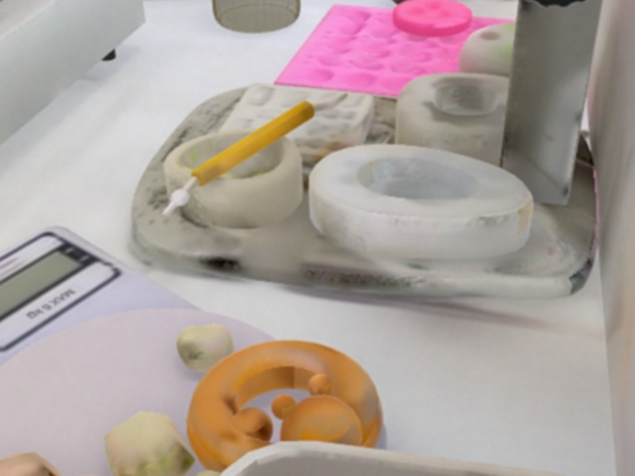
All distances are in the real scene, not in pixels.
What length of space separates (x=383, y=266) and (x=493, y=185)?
0.06m

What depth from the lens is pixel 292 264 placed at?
0.39 metres

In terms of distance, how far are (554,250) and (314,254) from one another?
106mm

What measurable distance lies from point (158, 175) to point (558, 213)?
0.20m

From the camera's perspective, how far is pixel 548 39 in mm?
376

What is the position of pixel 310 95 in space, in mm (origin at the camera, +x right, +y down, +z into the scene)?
(-4, -79, 493)

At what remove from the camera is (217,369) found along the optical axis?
295 mm

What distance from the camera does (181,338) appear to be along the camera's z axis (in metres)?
0.32

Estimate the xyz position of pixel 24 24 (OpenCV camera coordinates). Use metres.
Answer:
(-0.155, -0.113, 0.476)

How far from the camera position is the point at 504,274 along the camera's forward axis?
1.258 ft

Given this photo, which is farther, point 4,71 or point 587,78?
point 4,71

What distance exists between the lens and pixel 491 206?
38.0 centimetres

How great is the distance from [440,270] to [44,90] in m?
0.26

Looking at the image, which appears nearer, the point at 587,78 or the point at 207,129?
the point at 587,78

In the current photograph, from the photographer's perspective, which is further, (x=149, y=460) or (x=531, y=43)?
(x=531, y=43)

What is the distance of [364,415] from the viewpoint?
277 millimetres

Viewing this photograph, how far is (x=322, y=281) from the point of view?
0.39m
